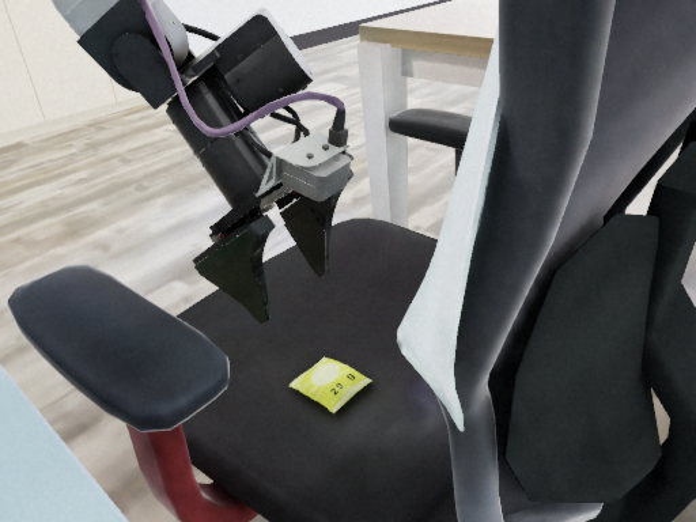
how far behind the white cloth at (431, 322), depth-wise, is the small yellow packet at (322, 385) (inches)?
13.9
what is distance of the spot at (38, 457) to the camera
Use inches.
7.2
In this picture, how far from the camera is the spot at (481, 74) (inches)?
30.7
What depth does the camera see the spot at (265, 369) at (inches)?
25.5
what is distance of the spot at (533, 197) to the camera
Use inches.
7.7
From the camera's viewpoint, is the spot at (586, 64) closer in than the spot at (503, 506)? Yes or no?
yes
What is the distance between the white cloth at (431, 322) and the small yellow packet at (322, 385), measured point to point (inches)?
14.8
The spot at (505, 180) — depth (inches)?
7.8
